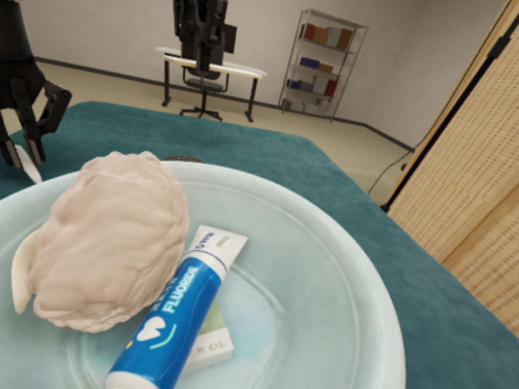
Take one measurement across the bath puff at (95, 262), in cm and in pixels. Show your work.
Actual span: about 10.6 cm
Endpoints: (49, 321), (171, 168)
Apparent span = sqrt((171 - 49)^2 + (321 - 168)^2) = 196 px
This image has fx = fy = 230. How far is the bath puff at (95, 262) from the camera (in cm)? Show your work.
Distance = focal length * actual span / apparent span = 230 * 10.6 / 196 = 12.4 cm
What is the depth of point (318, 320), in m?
0.189
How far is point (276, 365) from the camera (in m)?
0.189
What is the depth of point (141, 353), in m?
0.121
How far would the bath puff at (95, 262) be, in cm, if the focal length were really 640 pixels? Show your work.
Distance = focal length * actual span / apparent span = 640 * 10.6 / 196 = 34.6 cm
